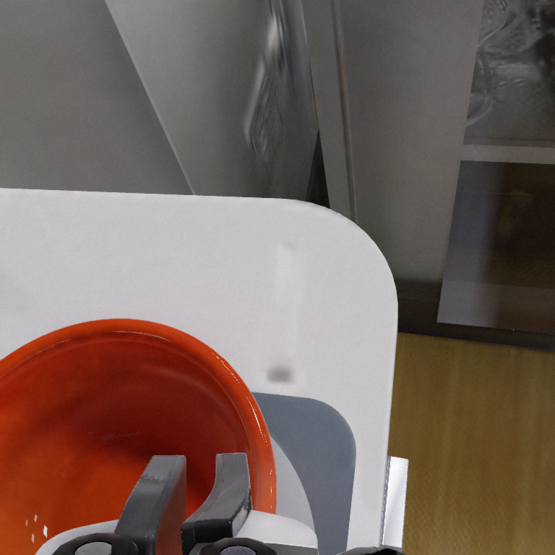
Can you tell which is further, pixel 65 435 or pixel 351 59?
pixel 351 59

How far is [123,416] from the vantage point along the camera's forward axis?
23.1 centimetres

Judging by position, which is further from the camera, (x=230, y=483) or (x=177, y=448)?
(x=177, y=448)

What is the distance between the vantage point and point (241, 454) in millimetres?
130

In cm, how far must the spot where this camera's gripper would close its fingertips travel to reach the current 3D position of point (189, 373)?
7.9

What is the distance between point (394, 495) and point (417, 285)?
0.652 m

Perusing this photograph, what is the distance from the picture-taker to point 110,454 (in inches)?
9.16

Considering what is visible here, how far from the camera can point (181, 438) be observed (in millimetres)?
229

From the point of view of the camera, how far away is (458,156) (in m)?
0.649

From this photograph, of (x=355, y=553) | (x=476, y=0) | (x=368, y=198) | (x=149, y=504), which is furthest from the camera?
(x=368, y=198)

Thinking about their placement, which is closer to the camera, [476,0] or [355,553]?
[355,553]

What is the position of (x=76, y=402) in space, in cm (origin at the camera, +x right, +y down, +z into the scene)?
(-7.1, 4.5, 22.5)

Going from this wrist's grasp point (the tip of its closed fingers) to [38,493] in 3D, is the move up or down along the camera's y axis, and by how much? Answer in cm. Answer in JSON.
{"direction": "down", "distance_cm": 2.8}

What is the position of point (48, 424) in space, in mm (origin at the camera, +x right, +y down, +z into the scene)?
(-81, 52, 223)

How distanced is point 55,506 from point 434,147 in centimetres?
52.8

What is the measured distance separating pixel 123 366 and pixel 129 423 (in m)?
0.027

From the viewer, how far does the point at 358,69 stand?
0.573m

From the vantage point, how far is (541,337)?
96.3 cm

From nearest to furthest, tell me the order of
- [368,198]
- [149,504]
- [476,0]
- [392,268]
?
[149,504], [476,0], [368,198], [392,268]

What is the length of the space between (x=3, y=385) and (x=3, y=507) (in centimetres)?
4.3

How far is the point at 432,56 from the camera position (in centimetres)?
54.6

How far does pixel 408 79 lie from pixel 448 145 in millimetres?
96

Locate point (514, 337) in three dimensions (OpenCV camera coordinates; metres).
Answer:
(0.369, 0.094, 0.982)

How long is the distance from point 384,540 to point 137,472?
10.3cm

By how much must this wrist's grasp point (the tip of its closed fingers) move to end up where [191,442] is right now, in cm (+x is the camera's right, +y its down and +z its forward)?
(-1.5, 1.1, 9.4)

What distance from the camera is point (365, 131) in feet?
2.107

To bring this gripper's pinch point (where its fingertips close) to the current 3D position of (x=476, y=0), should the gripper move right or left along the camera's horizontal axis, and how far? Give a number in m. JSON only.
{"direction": "right", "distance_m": 0.170}
